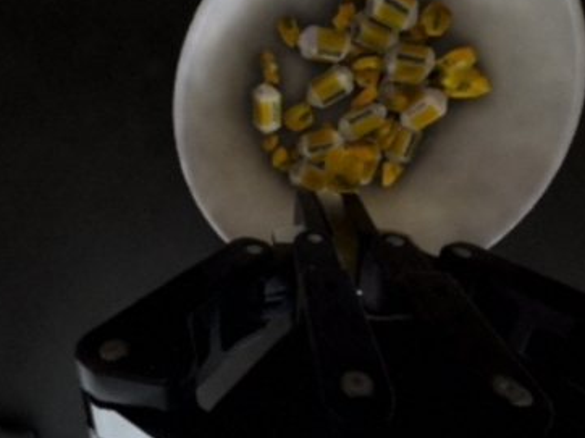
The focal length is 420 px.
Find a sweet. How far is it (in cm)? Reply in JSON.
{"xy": [419, 109], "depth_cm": 21.3}
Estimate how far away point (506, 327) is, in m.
0.117
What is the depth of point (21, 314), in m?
0.301
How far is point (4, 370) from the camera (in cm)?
32.6
